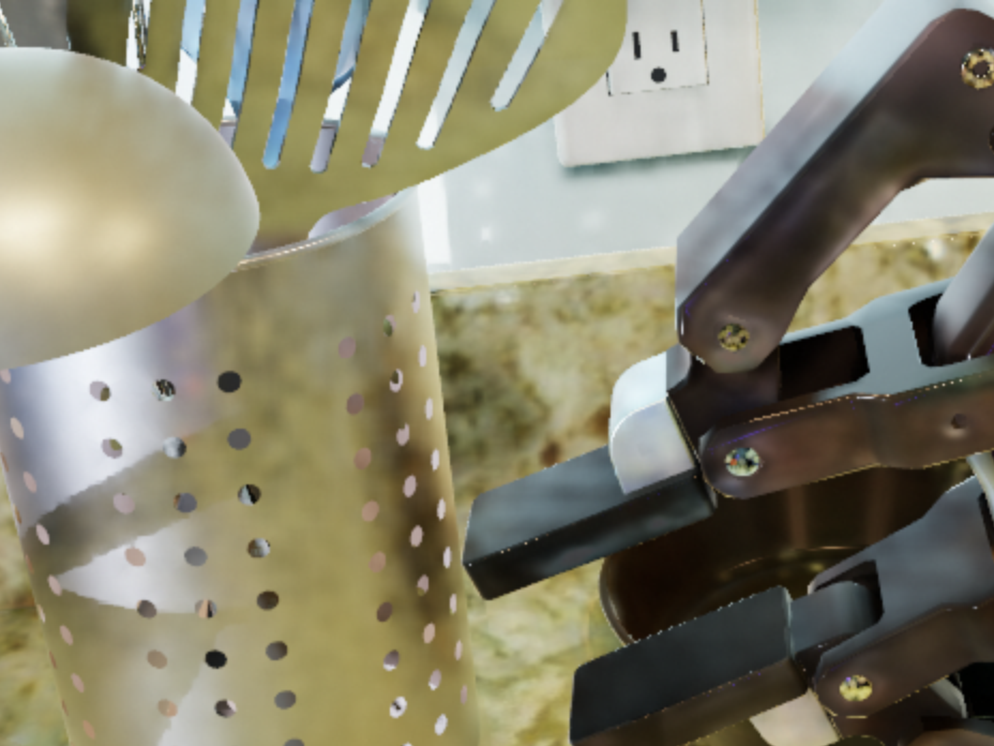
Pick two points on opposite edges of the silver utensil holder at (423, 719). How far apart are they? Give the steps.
Physical size ≈ 12.4 cm
Edge pixels: (36, 608), (454, 506)
Size in pixels = sqrt((454 - 36)^2 + (608 - 506)^2) = 430 px
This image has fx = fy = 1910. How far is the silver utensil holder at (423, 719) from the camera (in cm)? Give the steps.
Distance = focal length * physical size / size in pixels = 1910 * 12.4 / 430 = 55.1 cm
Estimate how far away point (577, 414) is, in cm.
65.2
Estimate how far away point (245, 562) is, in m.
0.47
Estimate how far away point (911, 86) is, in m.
0.24
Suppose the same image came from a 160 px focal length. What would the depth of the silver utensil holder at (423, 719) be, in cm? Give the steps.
Distance = focal length * physical size / size in pixels = 160 * 12.4 / 430 = 4.6 cm
